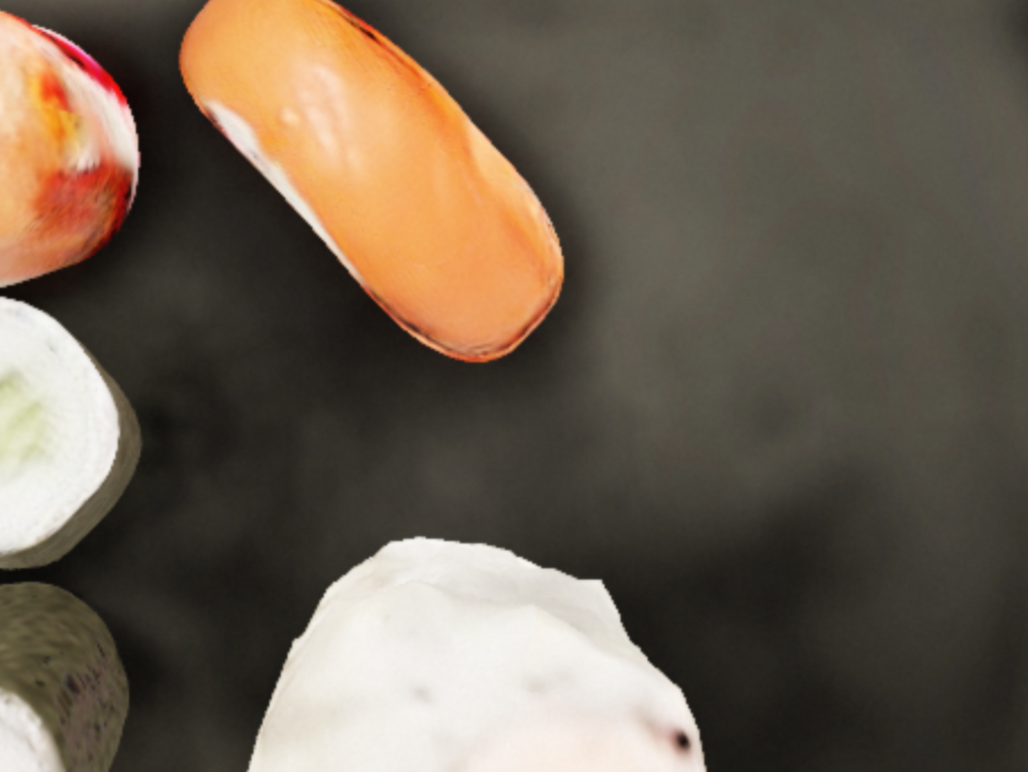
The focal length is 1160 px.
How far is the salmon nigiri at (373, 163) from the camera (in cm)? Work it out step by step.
Actual size ≈ 2.5 cm
Endpoints: (308, 224), (449, 95)
Size in pixels = sqrt((449 - 308)^2 + (224 - 95)^2) = 191 px
Distance = focal length * actual size / size in pixels = 1160 * 2.5 / 191 = 15.2 cm
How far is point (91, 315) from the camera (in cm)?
17.6
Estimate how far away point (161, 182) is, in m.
0.174
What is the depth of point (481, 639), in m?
0.088
